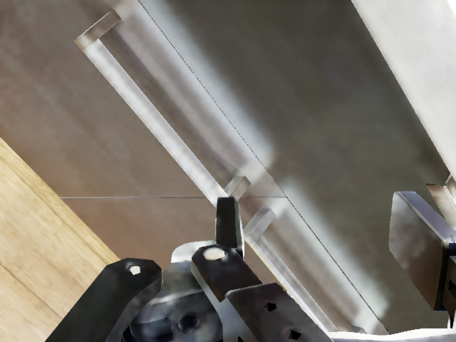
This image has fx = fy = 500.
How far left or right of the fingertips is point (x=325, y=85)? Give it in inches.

right: 1.0

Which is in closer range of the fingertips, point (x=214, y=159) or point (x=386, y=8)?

point (x=386, y=8)

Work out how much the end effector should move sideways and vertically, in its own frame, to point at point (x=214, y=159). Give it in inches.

left: 1.4, down: 2.4

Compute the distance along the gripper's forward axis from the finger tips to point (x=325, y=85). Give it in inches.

4.6

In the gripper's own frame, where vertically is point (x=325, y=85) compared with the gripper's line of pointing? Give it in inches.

up: 1.0

